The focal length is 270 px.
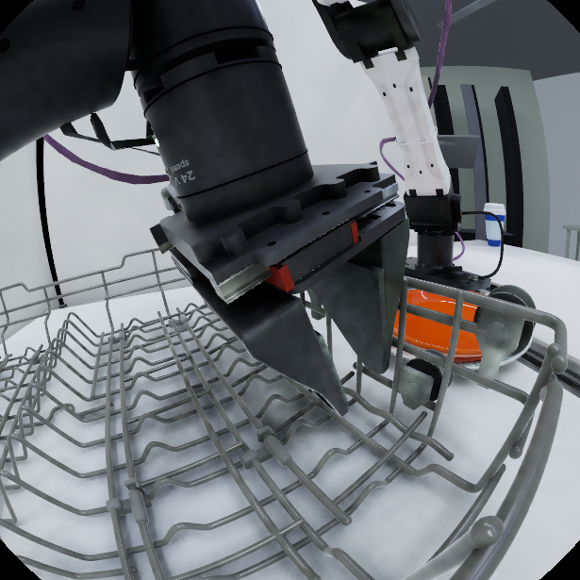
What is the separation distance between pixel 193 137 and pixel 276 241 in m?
0.044

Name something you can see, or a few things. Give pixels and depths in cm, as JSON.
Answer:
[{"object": "dish rack", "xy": [503, 315], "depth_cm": 7.8}]

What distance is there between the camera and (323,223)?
2.77 inches

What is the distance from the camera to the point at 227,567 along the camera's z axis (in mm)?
66

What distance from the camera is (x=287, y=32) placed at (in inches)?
18.39

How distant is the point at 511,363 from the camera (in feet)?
0.553

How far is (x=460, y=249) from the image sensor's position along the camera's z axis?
2.049ft

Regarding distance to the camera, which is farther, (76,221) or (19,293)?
(76,221)

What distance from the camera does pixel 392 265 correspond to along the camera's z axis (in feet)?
0.322

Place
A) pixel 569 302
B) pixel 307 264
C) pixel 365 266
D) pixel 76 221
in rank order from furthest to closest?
pixel 76 221
pixel 569 302
pixel 365 266
pixel 307 264

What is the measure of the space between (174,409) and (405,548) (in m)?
0.174

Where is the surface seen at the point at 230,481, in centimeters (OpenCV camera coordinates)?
(-3.2, 10.3, 11.5)

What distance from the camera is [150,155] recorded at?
1.630 feet

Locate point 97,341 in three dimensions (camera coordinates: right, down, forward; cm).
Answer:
(-26.1, 7.1, 29.0)

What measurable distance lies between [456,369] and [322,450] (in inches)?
3.43

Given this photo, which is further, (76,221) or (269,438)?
(76,221)

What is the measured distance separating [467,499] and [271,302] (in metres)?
0.135

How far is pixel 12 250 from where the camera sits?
1.120ft
